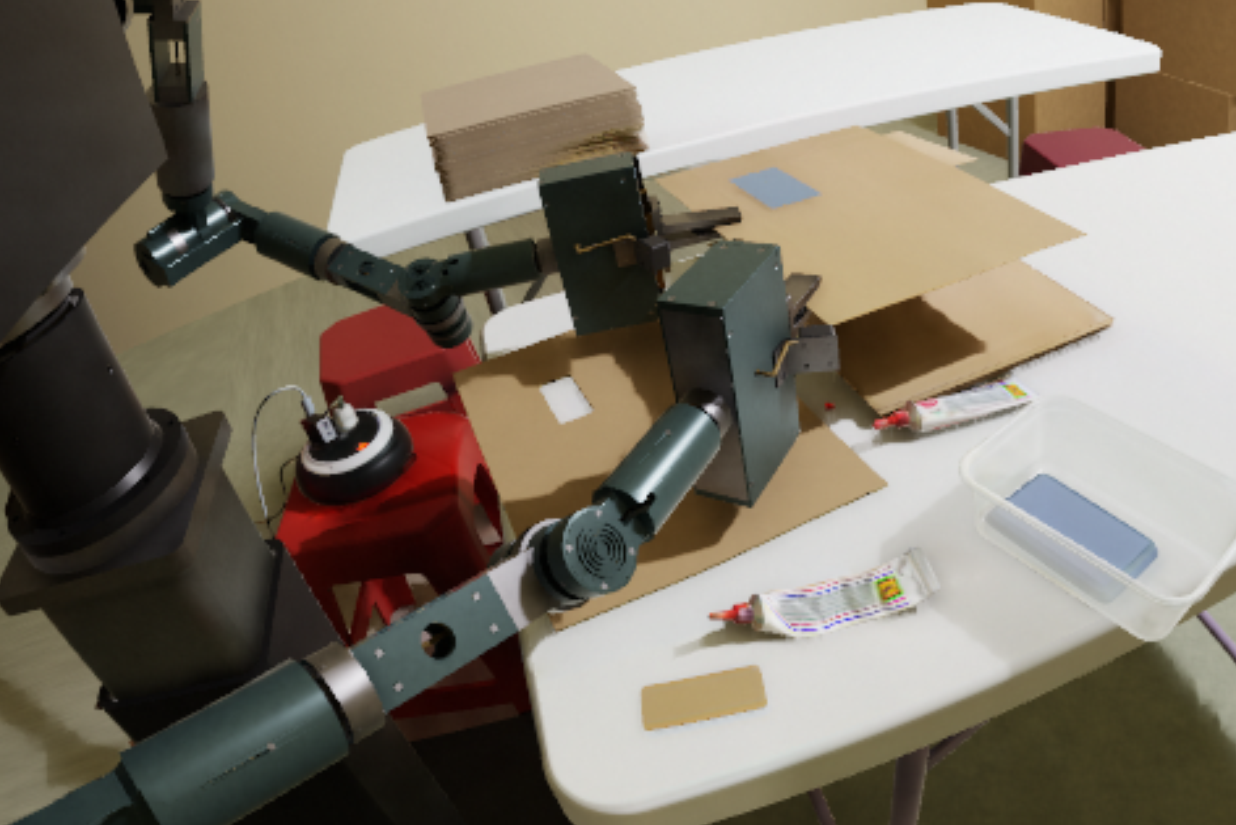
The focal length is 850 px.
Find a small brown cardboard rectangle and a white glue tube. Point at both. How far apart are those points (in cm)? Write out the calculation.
Small brown cardboard rectangle: at (710, 690), depth ≈ 47.1 cm
White glue tube: at (907, 577), depth ≈ 49.9 cm
Offset across the image ≈ 13.7 cm
Depth offset = 49.9 - 47.1 = 2.8 cm
Total distance = √(offset across the image² + depth offset²) = √(13.7² + 2.8²) = 14.0 cm
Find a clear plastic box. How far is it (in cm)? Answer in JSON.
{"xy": [1140, 483], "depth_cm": 49.4}
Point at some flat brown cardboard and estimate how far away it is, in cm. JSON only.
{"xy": [894, 231], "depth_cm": 67.0}
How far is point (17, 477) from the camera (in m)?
0.403
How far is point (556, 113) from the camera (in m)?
1.189
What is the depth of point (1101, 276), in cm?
74.5
